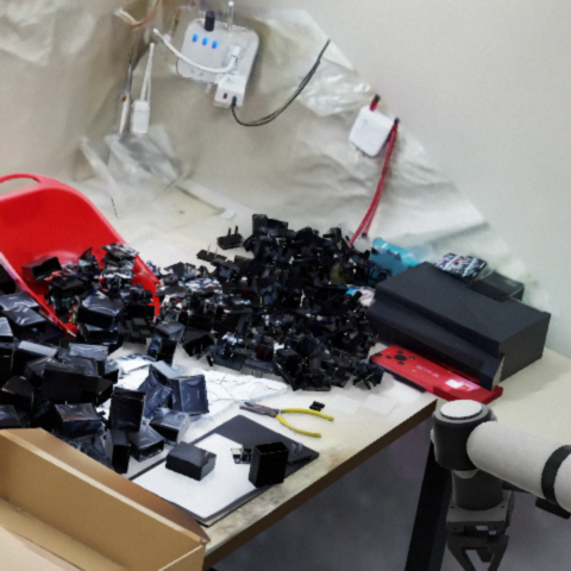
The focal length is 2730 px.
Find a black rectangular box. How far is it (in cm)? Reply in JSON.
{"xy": [186, 462], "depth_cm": 348.4}
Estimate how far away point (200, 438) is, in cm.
358.5
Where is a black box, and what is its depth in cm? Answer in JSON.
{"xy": [502, 331], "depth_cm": 384.9}
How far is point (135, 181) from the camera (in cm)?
422.9
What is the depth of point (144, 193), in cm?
421.5
